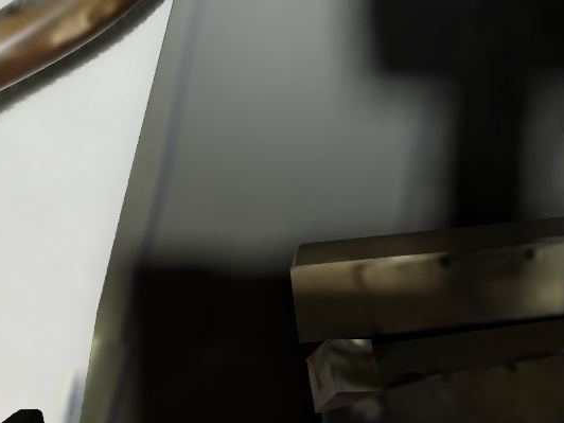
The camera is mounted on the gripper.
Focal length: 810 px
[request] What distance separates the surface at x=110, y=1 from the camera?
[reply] It's 15.4 centimeters away.
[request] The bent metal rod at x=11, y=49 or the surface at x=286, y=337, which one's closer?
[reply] That's the bent metal rod at x=11, y=49.
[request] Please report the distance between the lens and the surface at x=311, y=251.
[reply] Approximately 17.9 centimeters.
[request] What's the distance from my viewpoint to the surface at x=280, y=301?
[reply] 19.2 centimeters from the camera.
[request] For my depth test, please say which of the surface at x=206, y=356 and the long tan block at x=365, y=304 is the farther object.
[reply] The farther one is the surface at x=206, y=356.
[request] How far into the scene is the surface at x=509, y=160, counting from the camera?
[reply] It's roughly 17.5 centimeters from the lens.
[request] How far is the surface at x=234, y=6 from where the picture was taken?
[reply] Approximately 17.0 centimeters.
